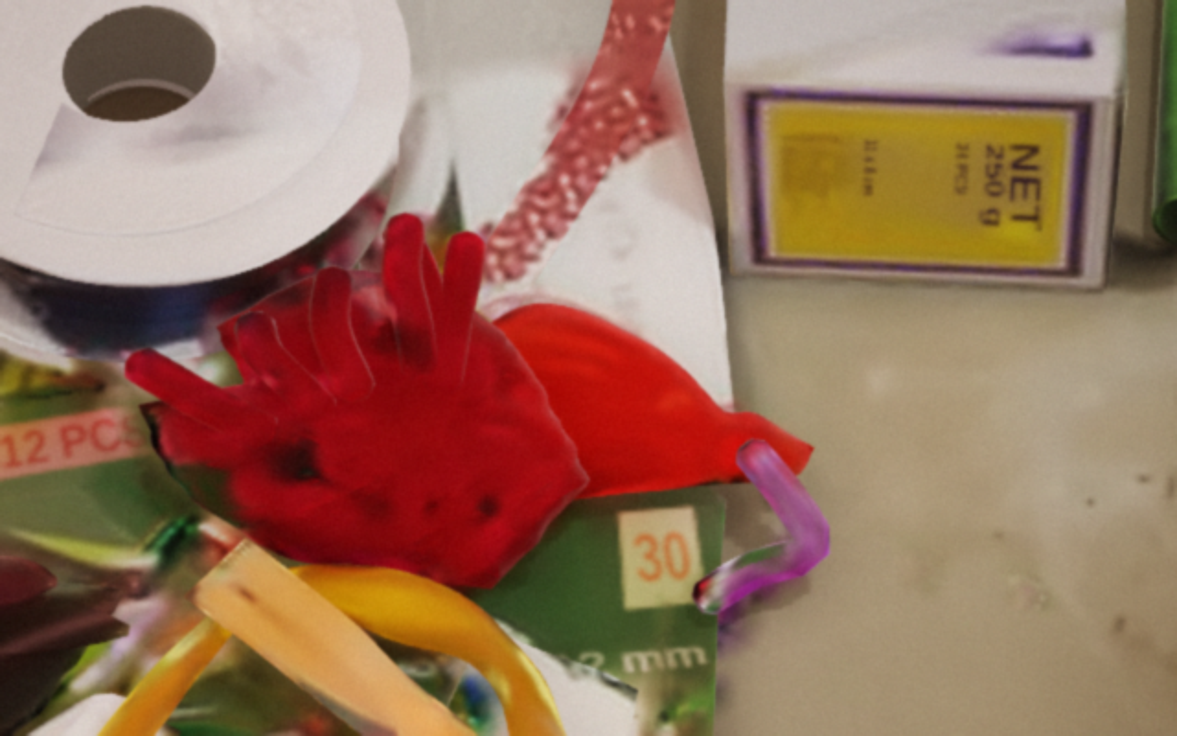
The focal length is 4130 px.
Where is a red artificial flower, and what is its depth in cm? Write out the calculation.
Location: (411, 437)
Opposite edges: (220, 518), (524, 359)
Apparent size = sqrt((524 - 220)**2 + (518 - 359)**2) = 343 px
Real size ~ 6.9 cm
Depth = focal length * real size / apparent size = 4130 * 6.9 / 343 = 83.1 cm
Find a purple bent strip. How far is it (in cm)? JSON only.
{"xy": [813, 523], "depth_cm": 82.3}
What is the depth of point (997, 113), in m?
0.839
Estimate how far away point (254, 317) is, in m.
0.832
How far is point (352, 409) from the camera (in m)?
0.824
